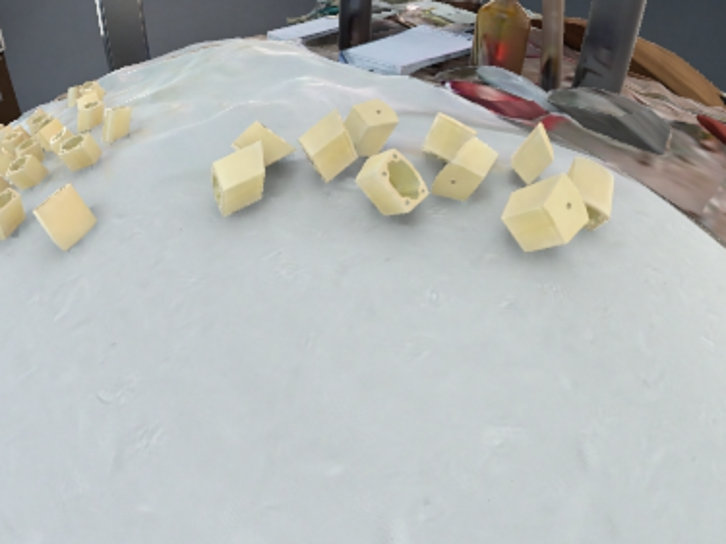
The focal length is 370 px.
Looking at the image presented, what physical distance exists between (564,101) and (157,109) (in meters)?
0.52

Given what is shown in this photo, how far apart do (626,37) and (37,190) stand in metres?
0.71

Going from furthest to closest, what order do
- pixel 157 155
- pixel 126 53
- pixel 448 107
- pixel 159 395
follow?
1. pixel 126 53
2. pixel 448 107
3. pixel 157 155
4. pixel 159 395

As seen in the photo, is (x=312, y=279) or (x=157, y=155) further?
(x=157, y=155)

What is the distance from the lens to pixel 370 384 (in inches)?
6.21

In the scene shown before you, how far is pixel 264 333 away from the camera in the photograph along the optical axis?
0.17m

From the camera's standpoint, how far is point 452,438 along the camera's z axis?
139 mm

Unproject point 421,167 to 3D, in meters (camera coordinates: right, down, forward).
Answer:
(0.047, -0.086, 0.294)

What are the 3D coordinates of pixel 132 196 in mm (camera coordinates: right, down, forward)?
(-191, -64, 264)

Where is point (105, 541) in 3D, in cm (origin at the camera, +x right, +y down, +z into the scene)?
(-10.6, 10.7, 9.6)

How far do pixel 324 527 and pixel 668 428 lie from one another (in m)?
0.17

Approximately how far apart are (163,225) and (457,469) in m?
0.23

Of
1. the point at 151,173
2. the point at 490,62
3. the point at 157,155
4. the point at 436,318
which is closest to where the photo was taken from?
the point at 436,318

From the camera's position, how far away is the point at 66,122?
43.4cm

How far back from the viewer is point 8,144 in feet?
1.10

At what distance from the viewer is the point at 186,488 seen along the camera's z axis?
0.12 meters

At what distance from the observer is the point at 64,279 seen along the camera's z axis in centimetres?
19.6

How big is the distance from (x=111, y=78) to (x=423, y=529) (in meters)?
0.82

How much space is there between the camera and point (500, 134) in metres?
0.36

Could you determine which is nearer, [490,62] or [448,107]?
[448,107]

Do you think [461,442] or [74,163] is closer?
[461,442]

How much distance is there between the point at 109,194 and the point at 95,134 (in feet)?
0.66

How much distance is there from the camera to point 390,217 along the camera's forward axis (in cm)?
24.3
